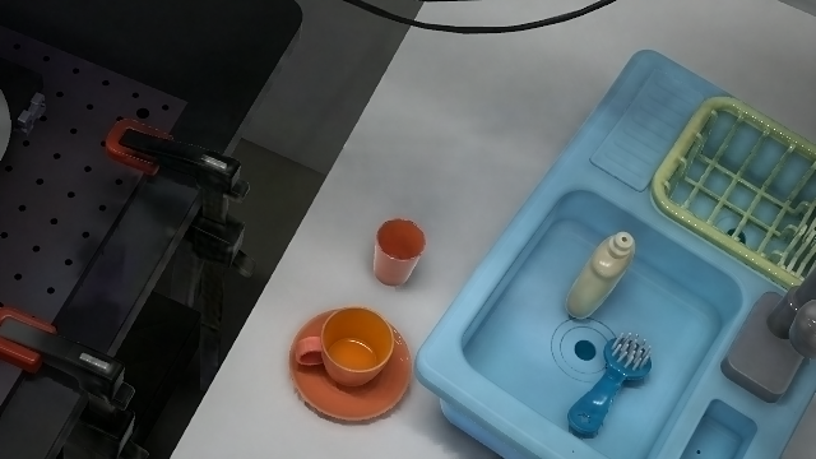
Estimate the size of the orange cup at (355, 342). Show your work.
Real size ~ 6.1 cm
Opposite edges: (325, 368), (385, 318)
Size in pixels = sqrt((385 - 325)**2 + (368 - 318)**2) = 78 px
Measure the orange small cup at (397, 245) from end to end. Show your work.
Real size ~ 5.9 cm
Opposite edges: (380, 281), (410, 221)
Size in pixels = sqrt((410 - 380)**2 + (281 - 221)**2) = 67 px
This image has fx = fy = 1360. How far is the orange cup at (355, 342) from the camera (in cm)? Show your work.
Depth = focal length * real size / size in pixels = 1360 * 6.1 / 78 = 106.4 cm
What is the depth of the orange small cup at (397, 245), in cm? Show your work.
Depth = focal length * real size / size in pixels = 1360 * 5.9 / 67 = 119.8 cm
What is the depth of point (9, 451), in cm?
90.5
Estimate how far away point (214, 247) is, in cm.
107.5
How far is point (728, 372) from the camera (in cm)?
103.1
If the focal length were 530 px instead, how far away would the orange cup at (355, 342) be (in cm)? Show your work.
Depth = focal length * real size / size in pixels = 530 * 6.1 / 78 = 41.4 cm
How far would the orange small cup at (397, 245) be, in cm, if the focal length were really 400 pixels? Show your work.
Depth = focal length * real size / size in pixels = 400 * 5.9 / 67 = 35.2 cm
